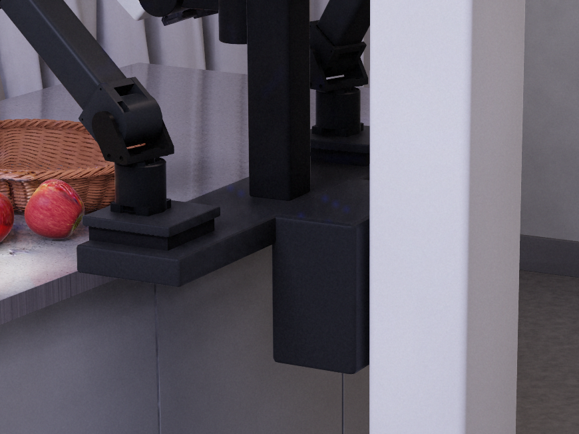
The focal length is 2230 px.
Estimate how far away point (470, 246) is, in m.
2.62
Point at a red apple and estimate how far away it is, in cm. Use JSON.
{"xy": [57, 201], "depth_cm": 284.2}
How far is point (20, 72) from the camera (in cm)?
381.6
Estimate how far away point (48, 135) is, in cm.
324.0
